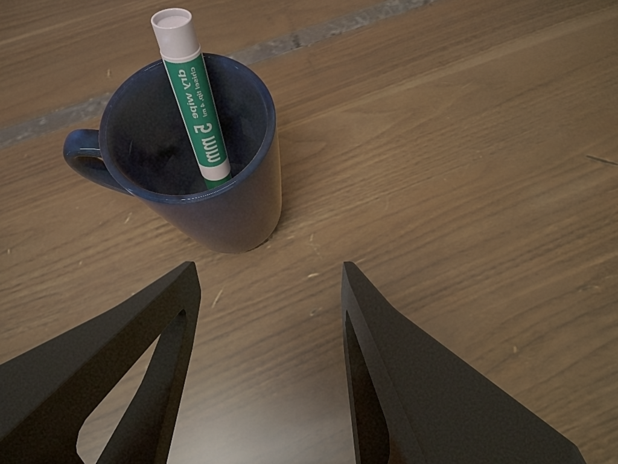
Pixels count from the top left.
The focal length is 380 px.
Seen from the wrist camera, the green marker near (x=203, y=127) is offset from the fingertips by 4.3 centimeters left.
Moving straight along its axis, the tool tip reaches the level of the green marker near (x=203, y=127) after 10.4 centimeters.
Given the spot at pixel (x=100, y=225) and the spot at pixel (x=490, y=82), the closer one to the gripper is the spot at pixel (x=100, y=225).
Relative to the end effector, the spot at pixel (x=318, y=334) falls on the right.
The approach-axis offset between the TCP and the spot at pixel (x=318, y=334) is 7.0 centimeters.
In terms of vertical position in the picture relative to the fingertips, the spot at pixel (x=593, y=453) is further down.
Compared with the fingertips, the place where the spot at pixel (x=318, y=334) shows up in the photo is lower.
